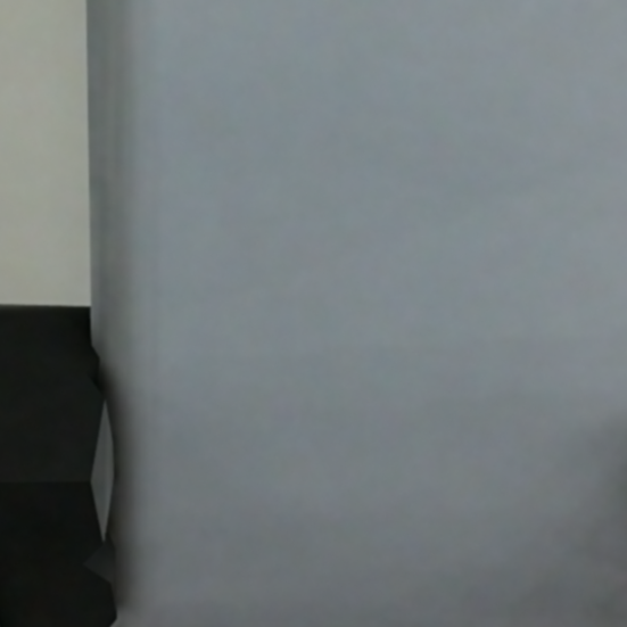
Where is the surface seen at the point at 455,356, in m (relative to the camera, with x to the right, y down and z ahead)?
(0.009, 0.003, 0.077)

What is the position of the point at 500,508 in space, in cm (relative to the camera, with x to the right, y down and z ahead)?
(1.2, 1.3, 8.0)

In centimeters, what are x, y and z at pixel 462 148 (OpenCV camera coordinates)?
(0.9, -1.0, 7.4)

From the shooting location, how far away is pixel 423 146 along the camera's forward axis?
7.4 cm

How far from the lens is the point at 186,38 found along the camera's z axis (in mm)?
71

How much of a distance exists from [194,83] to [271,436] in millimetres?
24

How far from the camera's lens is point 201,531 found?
0.080 m

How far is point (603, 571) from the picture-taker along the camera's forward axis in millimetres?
82

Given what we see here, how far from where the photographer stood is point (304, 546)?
81 mm

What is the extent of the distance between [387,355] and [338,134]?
0.049 feet

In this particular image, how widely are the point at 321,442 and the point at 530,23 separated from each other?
0.030 meters

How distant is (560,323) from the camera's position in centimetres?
7.7

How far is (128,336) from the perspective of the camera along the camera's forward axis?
0.252ft

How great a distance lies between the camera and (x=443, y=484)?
80 mm

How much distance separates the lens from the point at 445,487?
80 millimetres

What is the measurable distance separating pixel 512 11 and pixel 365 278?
0.062 ft
